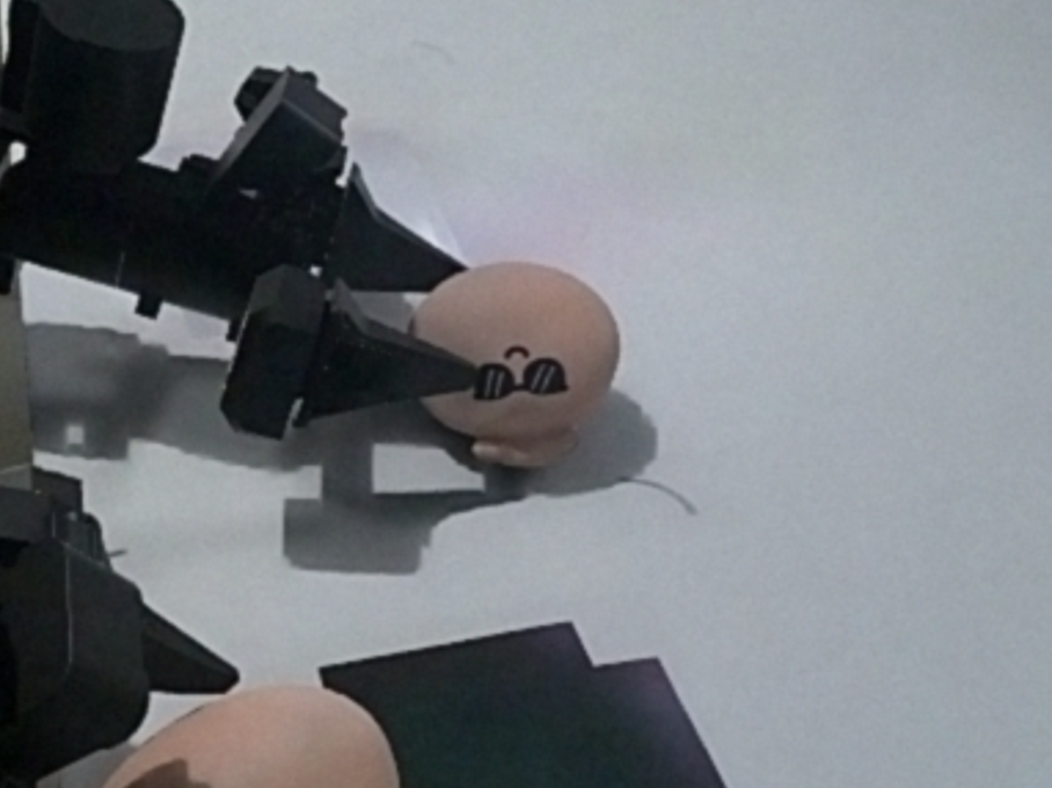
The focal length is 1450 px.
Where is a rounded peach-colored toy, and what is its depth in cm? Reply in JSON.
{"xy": [541, 318], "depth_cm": 62.0}
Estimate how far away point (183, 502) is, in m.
0.630
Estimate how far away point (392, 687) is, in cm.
55.6
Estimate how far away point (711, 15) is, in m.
1.012
